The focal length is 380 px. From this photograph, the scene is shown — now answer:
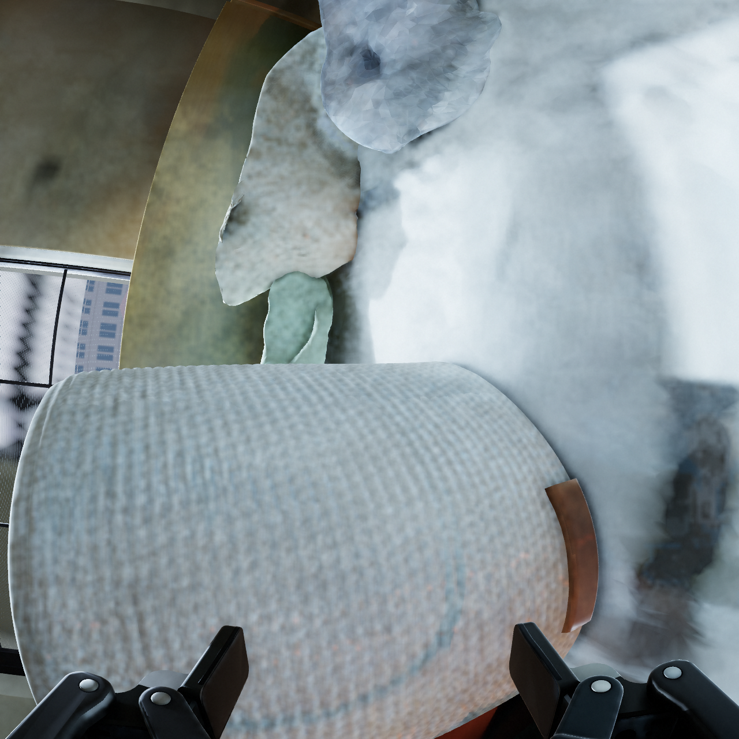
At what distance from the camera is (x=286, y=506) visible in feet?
0.561

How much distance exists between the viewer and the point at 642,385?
0.230m

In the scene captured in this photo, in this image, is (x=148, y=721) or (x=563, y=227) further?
(x=563, y=227)

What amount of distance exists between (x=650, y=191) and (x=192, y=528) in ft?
1.216

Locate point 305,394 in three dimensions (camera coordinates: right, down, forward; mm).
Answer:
(-41, 16, 245)

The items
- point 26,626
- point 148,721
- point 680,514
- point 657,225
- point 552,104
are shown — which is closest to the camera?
point 148,721

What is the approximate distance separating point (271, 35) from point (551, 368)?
1307mm

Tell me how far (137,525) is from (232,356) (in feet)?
2.494

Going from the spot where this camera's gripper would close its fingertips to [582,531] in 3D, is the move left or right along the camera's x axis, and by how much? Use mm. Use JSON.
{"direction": "right", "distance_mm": 151}

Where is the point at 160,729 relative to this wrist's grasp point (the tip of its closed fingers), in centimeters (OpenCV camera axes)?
(-4.5, -2.0, -6.6)

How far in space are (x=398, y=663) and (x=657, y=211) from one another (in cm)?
34.2

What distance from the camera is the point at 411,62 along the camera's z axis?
40.0 centimetres

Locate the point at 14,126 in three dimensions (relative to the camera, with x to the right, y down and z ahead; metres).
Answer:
(-0.952, -0.652, 0.558)

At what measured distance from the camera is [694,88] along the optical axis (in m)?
0.170

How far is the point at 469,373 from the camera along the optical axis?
346 mm

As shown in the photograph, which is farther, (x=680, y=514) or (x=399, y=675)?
(x=680, y=514)

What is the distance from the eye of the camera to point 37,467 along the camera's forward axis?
134mm

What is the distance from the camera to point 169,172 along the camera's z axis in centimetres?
75.6

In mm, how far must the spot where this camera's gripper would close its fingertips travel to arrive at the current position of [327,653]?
50

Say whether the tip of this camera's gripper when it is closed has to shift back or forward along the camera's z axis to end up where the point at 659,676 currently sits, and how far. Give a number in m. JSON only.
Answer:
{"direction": "back", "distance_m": 0.061}

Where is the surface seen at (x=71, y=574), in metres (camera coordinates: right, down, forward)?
(-0.125, 0.086, 0.110)

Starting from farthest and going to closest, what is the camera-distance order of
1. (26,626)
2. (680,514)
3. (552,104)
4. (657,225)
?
1. (552,104)
2. (657,225)
3. (680,514)
4. (26,626)

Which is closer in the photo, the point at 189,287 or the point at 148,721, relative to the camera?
the point at 148,721

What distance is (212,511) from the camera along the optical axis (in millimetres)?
155

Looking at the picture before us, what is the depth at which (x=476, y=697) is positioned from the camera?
0.173 metres

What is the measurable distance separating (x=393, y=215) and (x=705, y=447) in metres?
0.449

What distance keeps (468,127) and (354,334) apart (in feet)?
1.047
